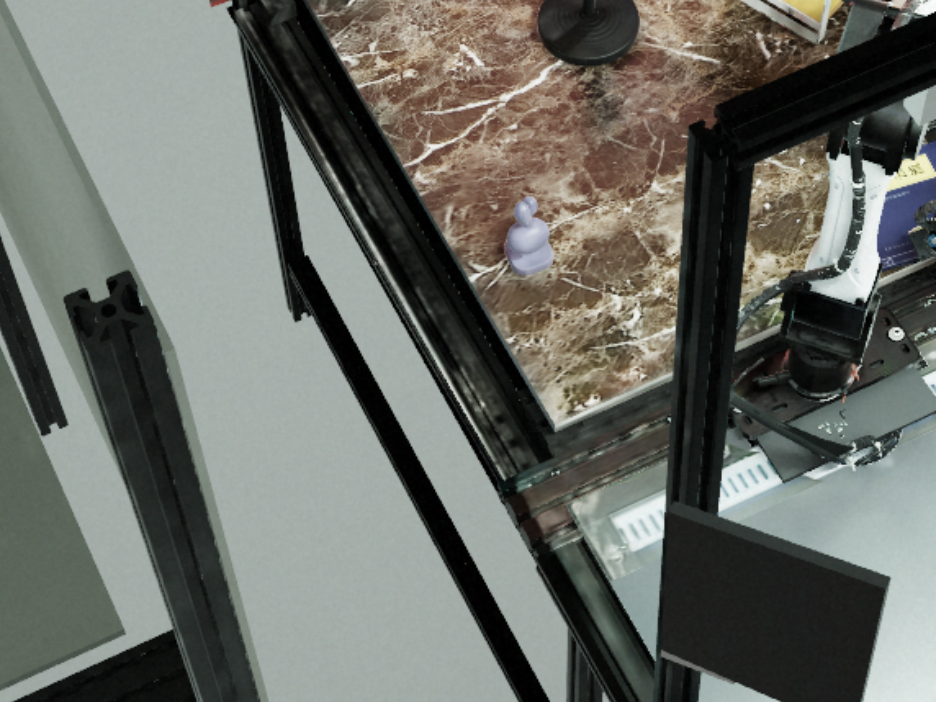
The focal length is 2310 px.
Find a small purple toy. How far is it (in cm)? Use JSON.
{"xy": [527, 254], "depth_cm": 239.0}
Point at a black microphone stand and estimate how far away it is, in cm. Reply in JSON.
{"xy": [585, 17], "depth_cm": 254.2}
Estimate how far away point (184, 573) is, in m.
1.520
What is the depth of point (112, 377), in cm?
127.5
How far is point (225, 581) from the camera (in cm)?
152.9
